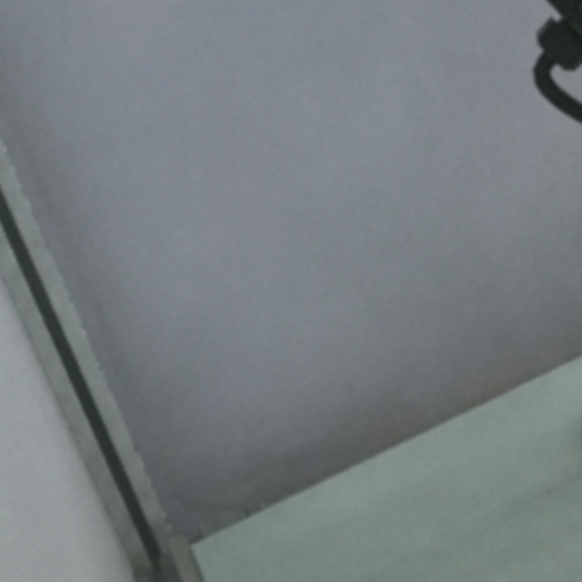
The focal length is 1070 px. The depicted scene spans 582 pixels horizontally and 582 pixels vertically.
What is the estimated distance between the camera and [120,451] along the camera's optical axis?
26.32 inches

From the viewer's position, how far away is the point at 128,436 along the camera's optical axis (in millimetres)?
669

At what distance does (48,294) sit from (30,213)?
49 millimetres

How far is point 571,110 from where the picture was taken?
1.698ft

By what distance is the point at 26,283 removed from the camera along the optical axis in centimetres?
65.2

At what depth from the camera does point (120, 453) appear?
0.669 m

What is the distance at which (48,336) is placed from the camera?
65.2 cm

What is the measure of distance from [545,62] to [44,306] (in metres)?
0.328

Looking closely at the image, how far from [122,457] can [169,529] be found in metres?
0.055

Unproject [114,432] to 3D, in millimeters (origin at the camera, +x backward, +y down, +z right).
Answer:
(-666, 85, -106)

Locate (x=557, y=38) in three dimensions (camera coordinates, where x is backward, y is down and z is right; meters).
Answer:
(-0.505, -0.122, 0.129)

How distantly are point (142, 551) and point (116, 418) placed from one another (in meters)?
0.086

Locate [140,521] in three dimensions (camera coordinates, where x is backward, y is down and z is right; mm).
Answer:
(-682, 143, -93)

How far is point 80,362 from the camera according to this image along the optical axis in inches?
25.89

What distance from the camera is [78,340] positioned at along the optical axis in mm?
656

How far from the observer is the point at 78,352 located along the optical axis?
65.7 cm
